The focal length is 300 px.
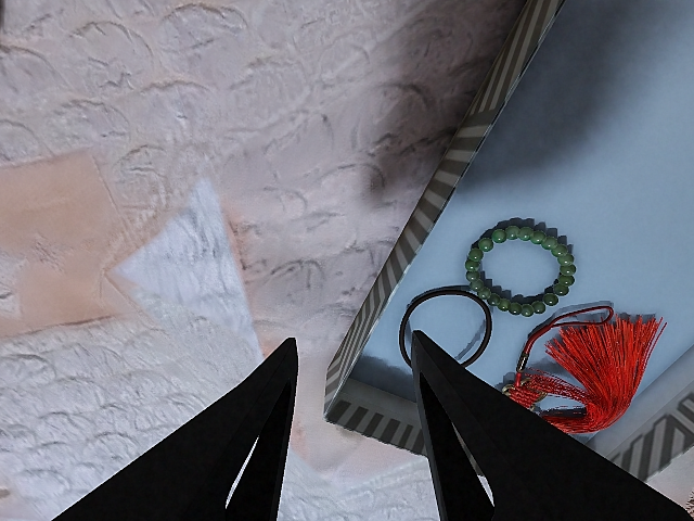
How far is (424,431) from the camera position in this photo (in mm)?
96

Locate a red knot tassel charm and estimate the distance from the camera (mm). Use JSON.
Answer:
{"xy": [621, 393], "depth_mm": 194}

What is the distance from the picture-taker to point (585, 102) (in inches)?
5.76

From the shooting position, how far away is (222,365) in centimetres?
20.8

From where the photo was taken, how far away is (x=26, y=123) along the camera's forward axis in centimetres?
15.2

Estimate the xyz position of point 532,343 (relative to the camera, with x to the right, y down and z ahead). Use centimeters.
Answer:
(12.3, 5.4, 19.4)

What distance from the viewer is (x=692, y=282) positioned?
0.184 meters

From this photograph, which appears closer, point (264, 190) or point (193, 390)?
point (264, 190)

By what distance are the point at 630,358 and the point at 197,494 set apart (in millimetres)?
253

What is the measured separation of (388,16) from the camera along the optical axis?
135mm

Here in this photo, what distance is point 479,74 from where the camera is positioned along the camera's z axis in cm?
14.3

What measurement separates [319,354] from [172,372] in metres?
0.104

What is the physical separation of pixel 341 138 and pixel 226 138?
0.059m

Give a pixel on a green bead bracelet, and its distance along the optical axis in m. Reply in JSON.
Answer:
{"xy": [518, 309], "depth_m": 0.180}

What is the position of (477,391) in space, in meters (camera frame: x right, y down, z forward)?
(0.030, 0.030, 0.068)

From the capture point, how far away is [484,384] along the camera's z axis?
7.0 centimetres

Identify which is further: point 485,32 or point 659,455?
point 659,455

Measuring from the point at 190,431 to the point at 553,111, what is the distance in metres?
0.195

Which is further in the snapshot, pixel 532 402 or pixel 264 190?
pixel 532 402
